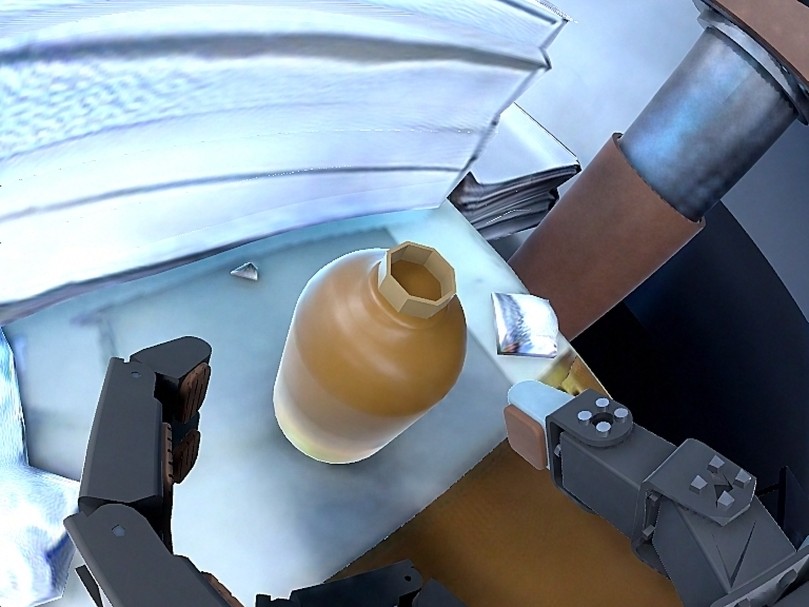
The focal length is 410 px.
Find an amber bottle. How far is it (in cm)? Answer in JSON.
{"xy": [405, 347], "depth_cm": 12.9}
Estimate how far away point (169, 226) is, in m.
0.17
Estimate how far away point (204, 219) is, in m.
0.19
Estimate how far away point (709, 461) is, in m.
0.07
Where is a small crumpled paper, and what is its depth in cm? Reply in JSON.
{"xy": [518, 333], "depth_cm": 29.2}
